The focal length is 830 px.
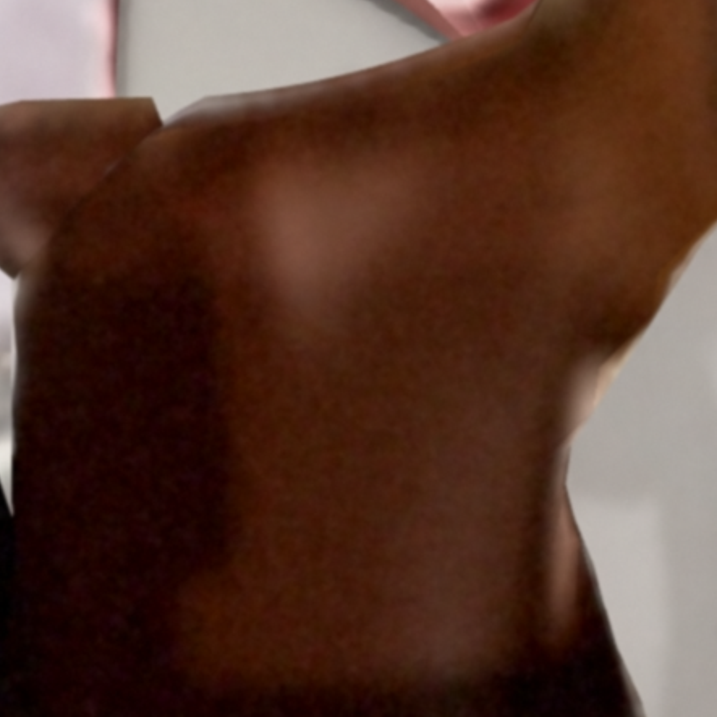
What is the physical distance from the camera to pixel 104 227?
6.5 cm

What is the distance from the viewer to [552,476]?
5.4 cm

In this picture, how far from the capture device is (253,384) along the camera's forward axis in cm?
5.5

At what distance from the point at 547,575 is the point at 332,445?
16 millimetres

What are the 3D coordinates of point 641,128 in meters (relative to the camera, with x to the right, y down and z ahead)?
(0.021, -0.017, 0.059)

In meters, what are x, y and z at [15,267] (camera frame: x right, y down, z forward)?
(-0.028, -0.008, 0.069)

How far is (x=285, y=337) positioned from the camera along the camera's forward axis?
56 mm

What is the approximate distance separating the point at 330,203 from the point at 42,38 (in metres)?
0.19

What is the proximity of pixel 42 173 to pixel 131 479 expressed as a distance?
3.0 cm

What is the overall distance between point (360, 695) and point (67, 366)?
0.103 feet

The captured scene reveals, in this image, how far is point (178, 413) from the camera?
56 mm

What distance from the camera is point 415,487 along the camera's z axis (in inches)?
2.00

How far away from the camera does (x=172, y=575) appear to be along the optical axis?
0.05 meters

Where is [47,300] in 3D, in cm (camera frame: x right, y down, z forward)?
(-2.4, -0.5, 6.5)

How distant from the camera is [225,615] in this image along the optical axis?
0.05 m

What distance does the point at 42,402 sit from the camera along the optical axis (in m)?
0.06

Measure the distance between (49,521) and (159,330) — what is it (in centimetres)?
1.5
